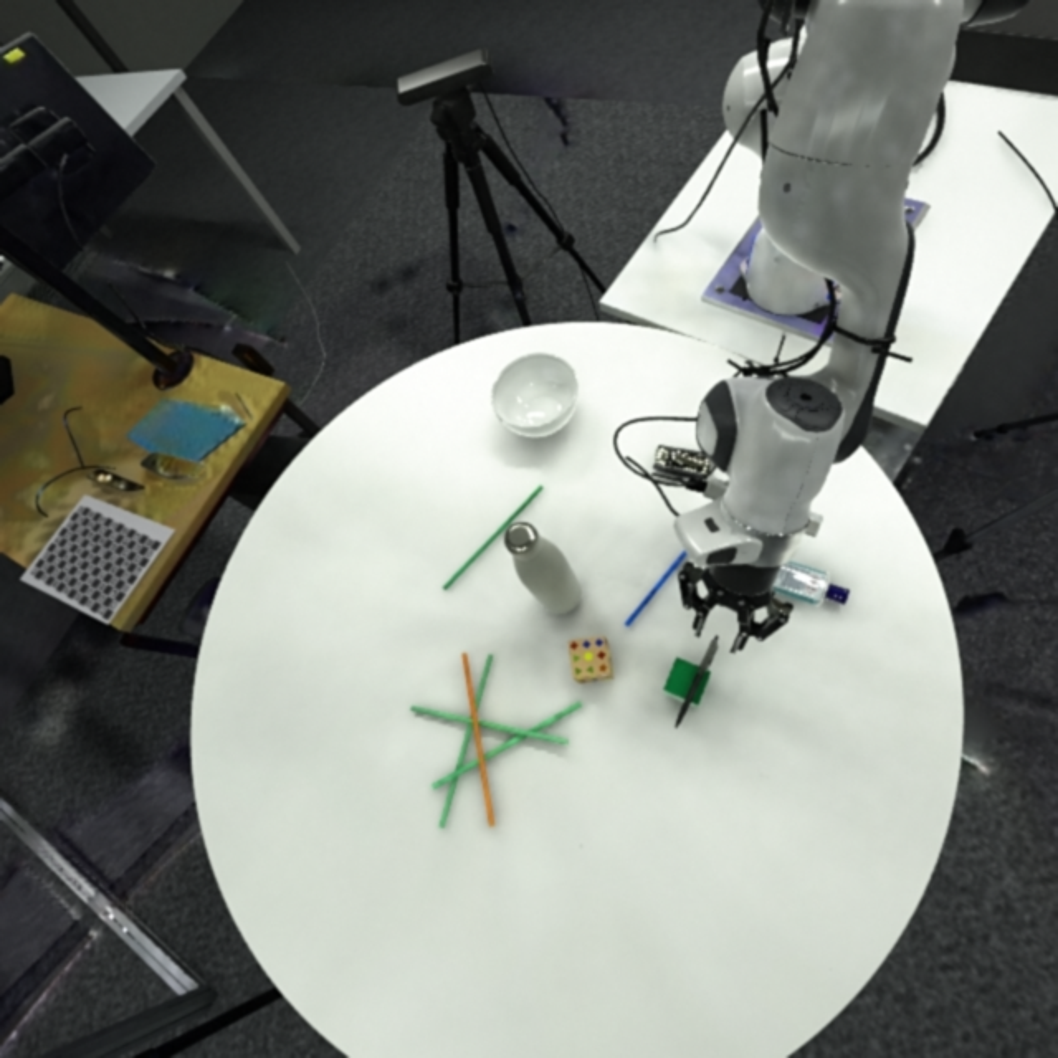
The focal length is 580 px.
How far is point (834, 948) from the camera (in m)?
0.68
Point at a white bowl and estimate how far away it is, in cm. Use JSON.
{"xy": [533, 402], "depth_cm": 107.2}
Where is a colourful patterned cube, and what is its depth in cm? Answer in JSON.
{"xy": [582, 660], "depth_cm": 82.6}
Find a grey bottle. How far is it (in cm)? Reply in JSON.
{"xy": [546, 587], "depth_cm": 78.5}
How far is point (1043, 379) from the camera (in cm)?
159.0
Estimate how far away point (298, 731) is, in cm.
95.1
